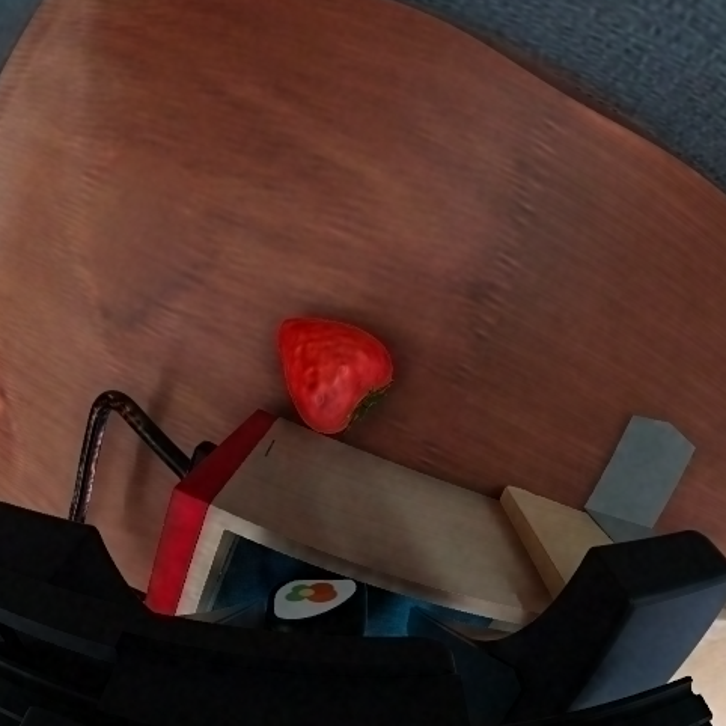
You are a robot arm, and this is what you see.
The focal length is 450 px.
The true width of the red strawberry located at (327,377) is 38mm.
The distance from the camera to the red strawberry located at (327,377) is 152mm.
